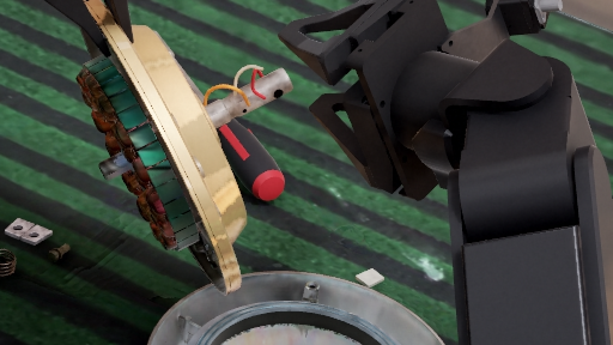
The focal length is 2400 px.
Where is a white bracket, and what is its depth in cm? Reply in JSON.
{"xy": [34, 241], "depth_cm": 161.0}
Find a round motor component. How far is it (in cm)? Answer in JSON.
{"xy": [174, 125], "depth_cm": 134.2}
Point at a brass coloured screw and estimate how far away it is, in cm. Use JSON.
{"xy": [55, 255], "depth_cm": 159.6}
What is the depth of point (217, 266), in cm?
147.6
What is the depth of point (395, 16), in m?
1.339
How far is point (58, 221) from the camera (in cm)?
163.7
